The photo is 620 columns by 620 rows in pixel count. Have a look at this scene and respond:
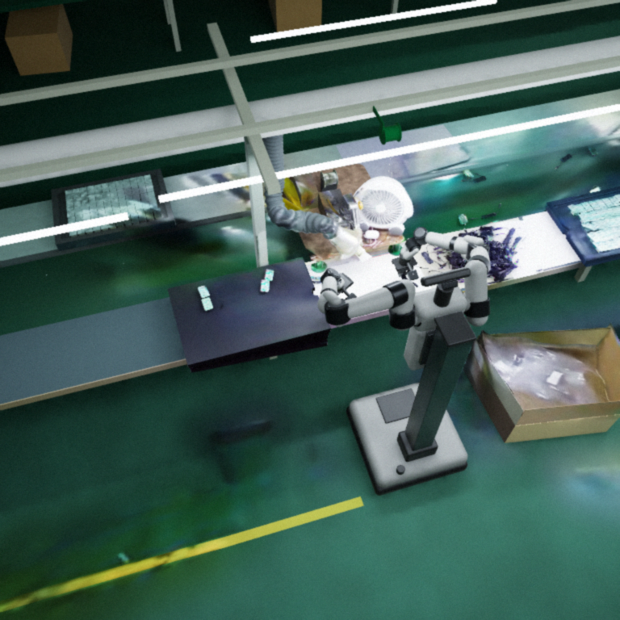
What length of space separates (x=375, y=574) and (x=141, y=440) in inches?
53.59

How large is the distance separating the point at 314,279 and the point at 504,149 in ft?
4.725

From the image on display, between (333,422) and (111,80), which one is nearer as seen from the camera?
(111,80)

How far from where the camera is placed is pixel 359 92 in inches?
99.97

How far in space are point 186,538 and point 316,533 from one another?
0.622 metres

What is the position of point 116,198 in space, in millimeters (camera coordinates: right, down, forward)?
(-991, -573, 3179)

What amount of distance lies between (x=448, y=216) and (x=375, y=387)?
1005mm

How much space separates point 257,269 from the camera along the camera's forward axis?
2.855m

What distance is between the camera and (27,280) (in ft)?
9.685

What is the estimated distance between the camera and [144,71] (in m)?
2.461

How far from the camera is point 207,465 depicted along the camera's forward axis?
3.179 meters

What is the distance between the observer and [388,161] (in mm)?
3437

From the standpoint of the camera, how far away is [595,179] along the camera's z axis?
337.4cm

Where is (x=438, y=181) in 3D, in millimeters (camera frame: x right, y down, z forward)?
(698, -698, 3363)

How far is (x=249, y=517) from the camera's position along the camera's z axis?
119.12 inches

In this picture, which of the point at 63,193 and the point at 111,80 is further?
the point at 63,193

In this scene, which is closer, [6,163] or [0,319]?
[6,163]
